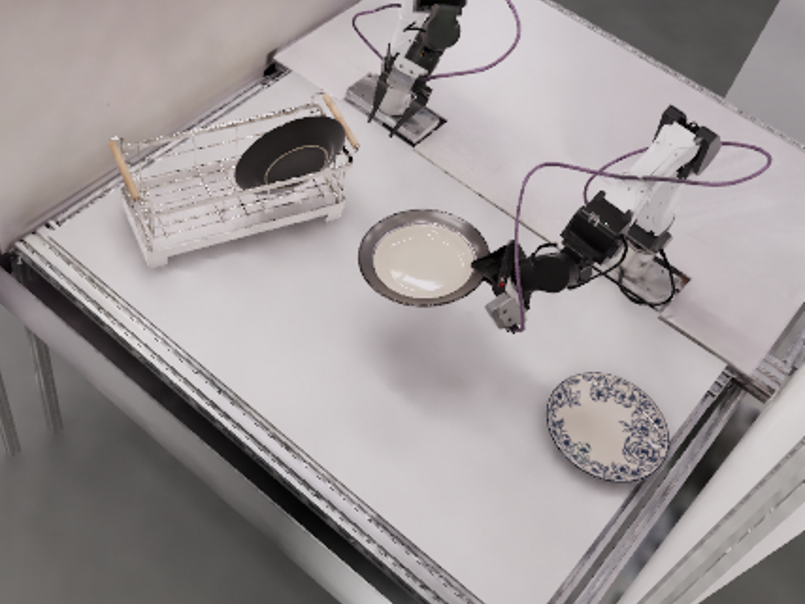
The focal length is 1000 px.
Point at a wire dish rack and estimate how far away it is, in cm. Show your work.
Pixel: (287, 182)
Endpoints: (126, 196), (354, 136)
Apparent size = sqrt((354 - 126)^2 + (196 - 136)^2) = 236 px
True size ≈ 45.0 cm
Distance = focal length * true size / apparent size = 1000 * 45.0 / 236 = 190.7 cm
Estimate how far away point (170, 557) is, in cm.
235.3
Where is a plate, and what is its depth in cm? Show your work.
Pixel: (413, 267)
Endpoints: (358, 258), (475, 258)
Apparent size = 475 - 358 = 117 px
True size ≈ 20.1 cm
Distance = focal length * true size / apparent size = 1000 * 20.1 / 117 = 171.8 cm
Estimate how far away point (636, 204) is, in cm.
153.8
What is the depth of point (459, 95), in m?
2.29
